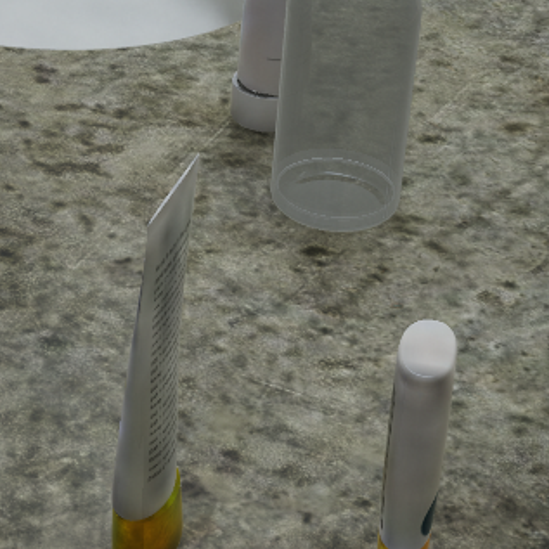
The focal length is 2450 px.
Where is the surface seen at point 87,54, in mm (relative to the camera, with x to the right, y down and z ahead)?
(-101, -119, 1325)

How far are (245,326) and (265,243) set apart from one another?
72mm

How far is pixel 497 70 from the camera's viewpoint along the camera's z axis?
1.342 meters

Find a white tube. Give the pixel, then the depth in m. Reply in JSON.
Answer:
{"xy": [151, 461], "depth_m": 0.943}

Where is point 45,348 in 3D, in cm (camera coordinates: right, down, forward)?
(-10.2, 3.3, 109.1)

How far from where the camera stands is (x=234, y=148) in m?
1.252

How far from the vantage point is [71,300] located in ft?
3.691

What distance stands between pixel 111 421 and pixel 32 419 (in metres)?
0.034

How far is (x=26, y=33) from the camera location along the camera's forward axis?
165.6cm

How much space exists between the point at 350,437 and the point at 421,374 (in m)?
0.167

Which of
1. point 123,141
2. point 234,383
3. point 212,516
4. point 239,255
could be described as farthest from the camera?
point 123,141

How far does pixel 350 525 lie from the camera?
100.2 centimetres

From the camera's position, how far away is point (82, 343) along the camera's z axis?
3.598 ft

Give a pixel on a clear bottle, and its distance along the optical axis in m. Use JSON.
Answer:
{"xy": [364, 58], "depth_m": 1.135}

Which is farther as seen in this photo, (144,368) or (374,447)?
(374,447)

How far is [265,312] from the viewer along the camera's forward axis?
44.40 inches

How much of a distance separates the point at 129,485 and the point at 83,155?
1.071 ft

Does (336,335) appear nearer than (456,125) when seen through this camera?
Yes

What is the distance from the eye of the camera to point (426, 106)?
130.3cm
